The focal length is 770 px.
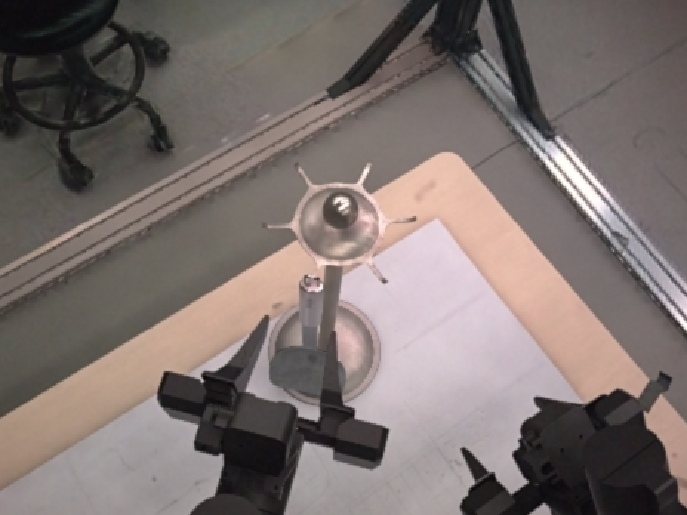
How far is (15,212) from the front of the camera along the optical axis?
181.3 cm

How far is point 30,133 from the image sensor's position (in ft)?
6.21

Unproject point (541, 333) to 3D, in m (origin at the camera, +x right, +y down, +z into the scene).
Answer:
(0.276, 0.107, 1.088)

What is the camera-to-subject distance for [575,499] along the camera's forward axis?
0.62 m

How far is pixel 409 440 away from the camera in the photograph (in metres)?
1.00

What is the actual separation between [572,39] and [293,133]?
2.641 feet

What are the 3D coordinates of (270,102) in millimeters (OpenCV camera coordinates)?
(-186, -392, 1959)

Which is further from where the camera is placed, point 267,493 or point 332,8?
point 332,8

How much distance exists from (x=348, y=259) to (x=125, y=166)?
4.370 feet

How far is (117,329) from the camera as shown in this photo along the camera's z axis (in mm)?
1716

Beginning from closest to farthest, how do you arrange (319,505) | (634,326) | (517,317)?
(319,505) → (517,317) → (634,326)

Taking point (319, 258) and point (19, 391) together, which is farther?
point (19, 391)

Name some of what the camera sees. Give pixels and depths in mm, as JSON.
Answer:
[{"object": "black stool", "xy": [37, 15], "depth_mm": 1498}, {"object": "silver utensil stand", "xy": [319, 219], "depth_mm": 676}, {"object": "spatula", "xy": [305, 369], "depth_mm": 955}]

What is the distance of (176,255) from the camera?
5.873 ft

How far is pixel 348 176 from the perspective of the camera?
74.36 inches

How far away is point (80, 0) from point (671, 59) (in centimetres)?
149.0

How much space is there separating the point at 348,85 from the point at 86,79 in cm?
63.1

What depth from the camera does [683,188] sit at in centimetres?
191.8
